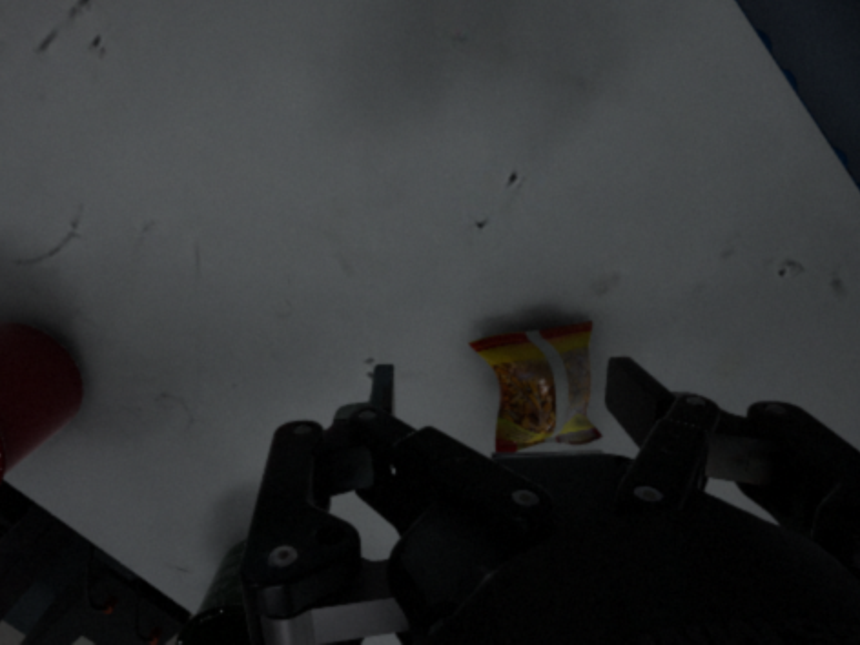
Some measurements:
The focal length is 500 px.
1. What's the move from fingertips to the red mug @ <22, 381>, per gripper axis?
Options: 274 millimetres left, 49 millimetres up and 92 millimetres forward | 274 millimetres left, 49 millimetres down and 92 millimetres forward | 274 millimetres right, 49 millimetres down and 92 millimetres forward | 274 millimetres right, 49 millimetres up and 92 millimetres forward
274 millimetres left, 49 millimetres down and 92 millimetres forward
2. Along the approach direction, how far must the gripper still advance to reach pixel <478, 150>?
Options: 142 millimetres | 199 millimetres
142 millimetres
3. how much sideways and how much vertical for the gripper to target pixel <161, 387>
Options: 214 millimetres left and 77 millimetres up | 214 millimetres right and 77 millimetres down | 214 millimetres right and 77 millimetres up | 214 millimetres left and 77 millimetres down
214 millimetres left and 77 millimetres down
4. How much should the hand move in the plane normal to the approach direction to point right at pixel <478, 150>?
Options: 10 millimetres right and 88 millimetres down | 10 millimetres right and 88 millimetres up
10 millimetres right and 88 millimetres up
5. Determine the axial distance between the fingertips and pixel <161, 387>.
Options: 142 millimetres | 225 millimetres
142 millimetres
